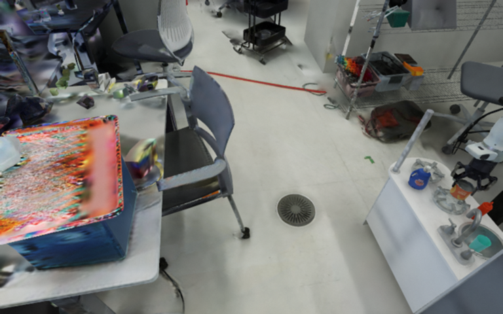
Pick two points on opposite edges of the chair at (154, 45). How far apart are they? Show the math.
Real span ~ 62.8 cm
Edges: (113, 43), (192, 48)
Span in the image = sqrt((192 - 113)**2 + (48 - 43)**2) = 79 px
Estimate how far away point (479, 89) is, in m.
1.83
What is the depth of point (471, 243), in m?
1.15
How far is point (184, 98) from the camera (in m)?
1.40
